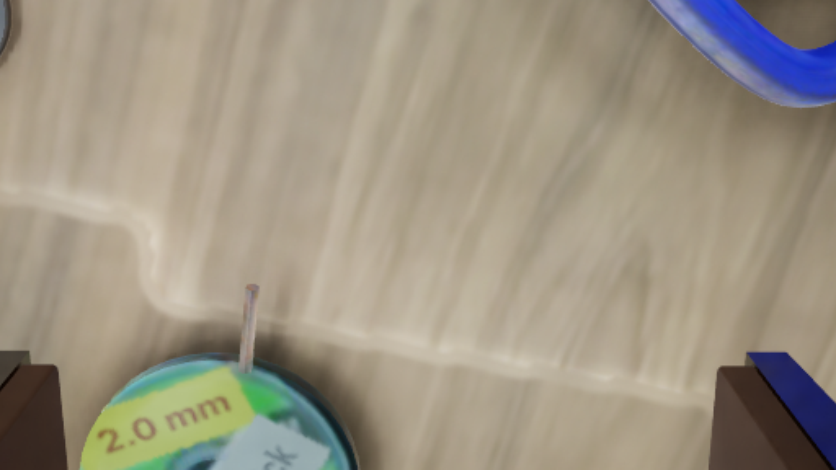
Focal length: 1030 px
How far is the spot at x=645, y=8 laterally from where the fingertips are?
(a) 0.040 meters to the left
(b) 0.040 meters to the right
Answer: b
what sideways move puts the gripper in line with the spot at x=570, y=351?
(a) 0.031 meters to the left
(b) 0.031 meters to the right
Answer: b
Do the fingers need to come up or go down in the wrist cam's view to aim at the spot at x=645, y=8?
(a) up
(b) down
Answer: a
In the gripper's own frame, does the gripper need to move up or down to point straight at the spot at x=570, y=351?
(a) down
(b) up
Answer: a
